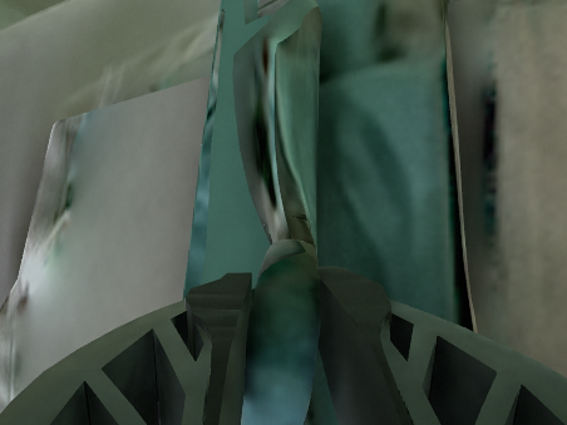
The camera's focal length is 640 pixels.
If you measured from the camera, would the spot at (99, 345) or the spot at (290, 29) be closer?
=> the spot at (99, 345)
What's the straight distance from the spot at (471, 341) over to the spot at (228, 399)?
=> 0.028 m
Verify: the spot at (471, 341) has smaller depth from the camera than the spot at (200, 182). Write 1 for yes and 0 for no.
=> 1
